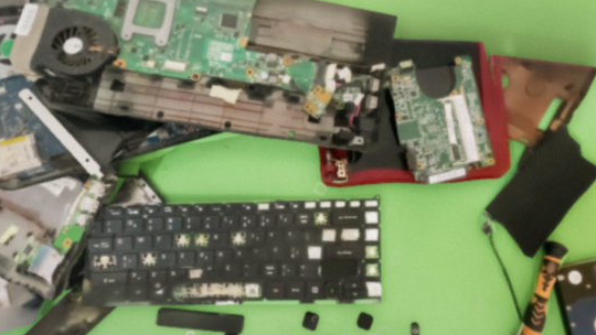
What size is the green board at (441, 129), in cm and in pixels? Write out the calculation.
Real span: about 12.5 cm
Opposite edges: (433, 68), (448, 180)
Span in pixels = sqrt((448 - 433)^2 + (180 - 68)^2) = 113 px
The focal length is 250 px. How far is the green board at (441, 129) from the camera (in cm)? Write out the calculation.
Distance = focal length * real span / span in pixels = 250 * 12.5 / 113 = 27.7 cm
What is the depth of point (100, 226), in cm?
25.5
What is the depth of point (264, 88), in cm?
23.9
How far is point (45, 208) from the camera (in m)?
0.269
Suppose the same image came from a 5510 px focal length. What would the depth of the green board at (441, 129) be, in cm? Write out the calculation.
Distance = focal length * real span / span in pixels = 5510 * 12.5 / 113 = 609.5 cm
